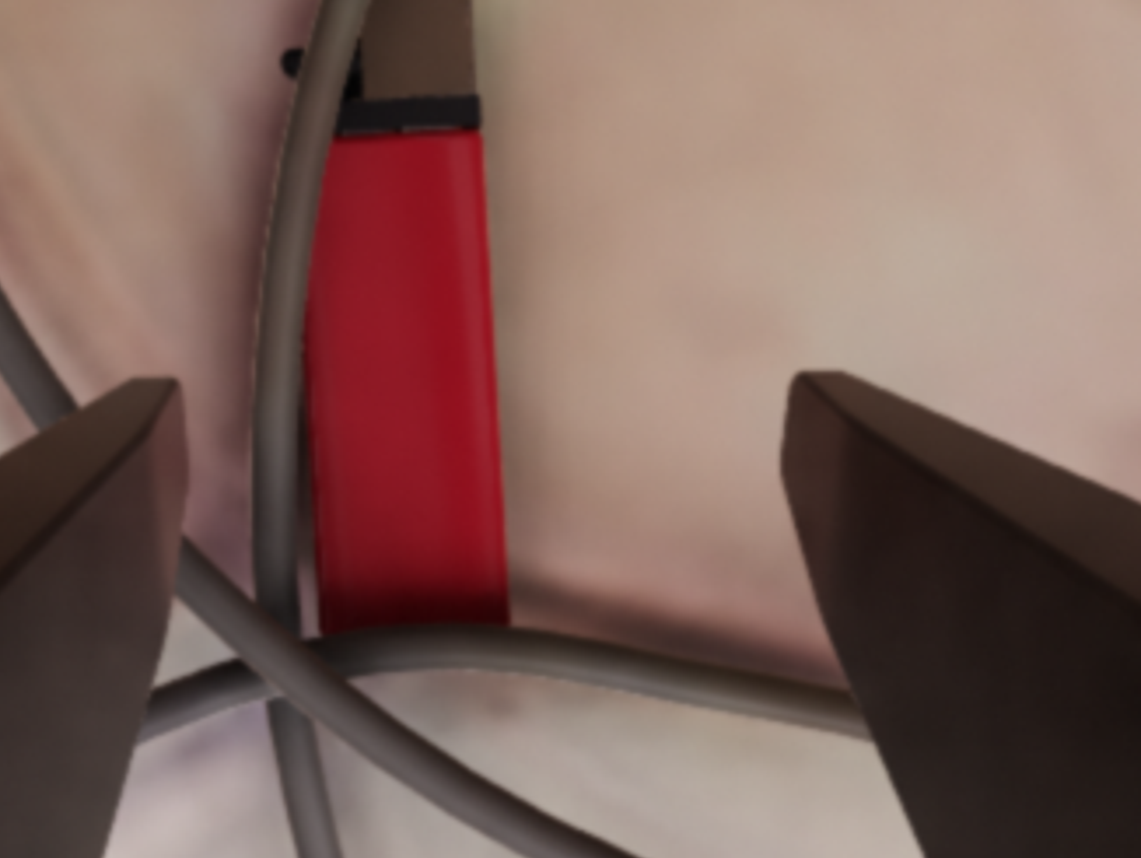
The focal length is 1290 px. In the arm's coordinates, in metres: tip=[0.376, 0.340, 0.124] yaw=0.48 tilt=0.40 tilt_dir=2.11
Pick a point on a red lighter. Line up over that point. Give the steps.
Red lighter: pixel (383, 365)
Going straight down, the gripper lands at: (469, 389)
Offset right in the image ≈ -0.011 m
Offset up in the image ≈ 0.003 m
Image right, in the arm's axes = (cos(yaw), sin(yaw)) = (cos(0.48), sin(0.48)) = (0.887, 0.462)
Image up, in the arm's axes = (-sin(yaw), cos(yaw)) = (-0.462, 0.887)
Move = offset right · image right + offset up · image up = -0.011 · (0.887, 0.462) + 0.003 · (-0.462, 0.887) = (-0.011, -0.002) m
Target = tip + move = (0.376, 0.340) + (-0.011, -0.002) = (0.365, 0.338) m
Length of the move = √((-0.011)² + (-0.002)²) = 0.011 m
Lined up to begin with (within 0.02 m)? 0.011 < 0.02, so yes
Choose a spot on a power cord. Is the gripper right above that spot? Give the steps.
Power cord: pixel (271, 625)
Going straight down, the gripper lands at: (469, 389)
Offset right in the image ≈ -0.023 m
Offset up in the image ≈ -0.025 m
Image right, in the arm's axes = (cos(yaw), sin(yaw)) = (cos(0.48), sin(0.48)) = (0.887, 0.462)
Image up, in the arm's axes = (-sin(yaw), cos(yaw)) = (-0.462, 0.887)
Move = offset right · image right + offset up · image up = -0.023 · (0.887, 0.462) + (-0.025) · (-0.462, 0.887) = (-0.009, -0.033) m
Target = tip + move = (0.376, 0.340) + (-0.009, -0.033) = (0.367, 0.307) m
Length of the move = √((-0.009)² + (-0.033)²) = 0.034 m
Lined up (within 0.02 m)? 0.034 ≥ 0.02, so no
